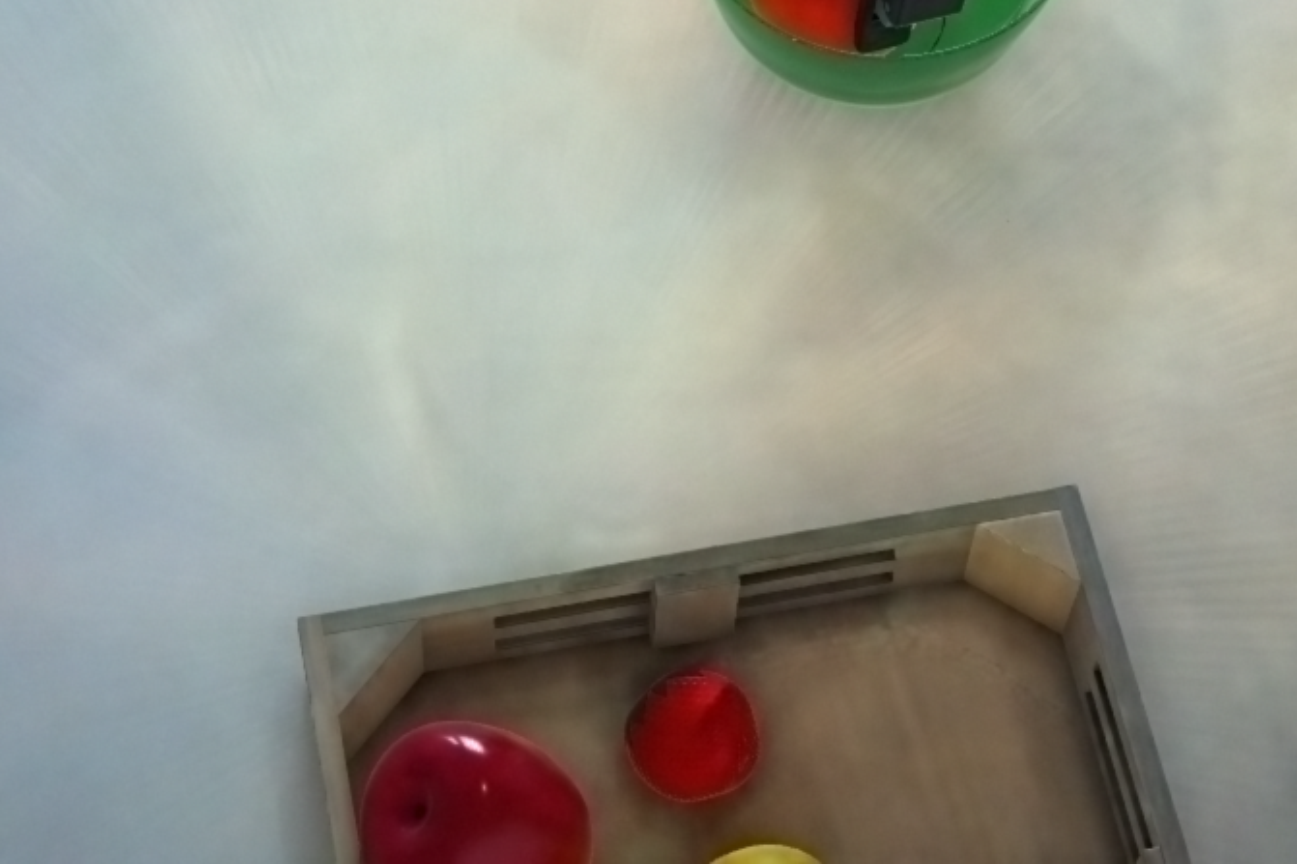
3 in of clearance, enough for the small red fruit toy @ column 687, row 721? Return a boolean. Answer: True
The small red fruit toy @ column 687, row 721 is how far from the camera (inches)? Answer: I'd say 44.9 in.
